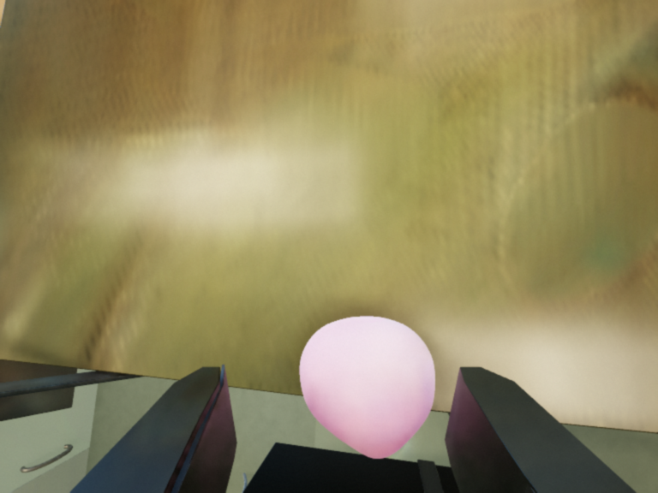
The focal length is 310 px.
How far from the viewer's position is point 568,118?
4.69 inches

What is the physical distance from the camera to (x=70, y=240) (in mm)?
148

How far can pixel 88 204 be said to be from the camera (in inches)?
5.86

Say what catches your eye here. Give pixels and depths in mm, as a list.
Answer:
- pink rounded toy (387, 360): 82 mm

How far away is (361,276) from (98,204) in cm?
13.0

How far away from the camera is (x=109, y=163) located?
5.89 inches

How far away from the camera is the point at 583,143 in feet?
0.385

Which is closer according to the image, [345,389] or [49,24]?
[345,389]

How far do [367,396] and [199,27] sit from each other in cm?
17.7

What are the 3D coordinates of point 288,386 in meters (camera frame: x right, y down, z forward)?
(-0.016, 0.056, 0.124)

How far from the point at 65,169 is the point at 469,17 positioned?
0.653 ft

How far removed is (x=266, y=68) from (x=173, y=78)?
47mm

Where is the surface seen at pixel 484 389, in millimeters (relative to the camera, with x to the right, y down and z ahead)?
(32, 29, 64)

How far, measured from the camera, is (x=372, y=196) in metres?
0.128

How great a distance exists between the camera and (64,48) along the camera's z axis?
0.163 meters

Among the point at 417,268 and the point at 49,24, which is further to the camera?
the point at 49,24

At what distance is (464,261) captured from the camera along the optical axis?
119 mm

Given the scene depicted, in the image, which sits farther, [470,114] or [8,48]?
[8,48]
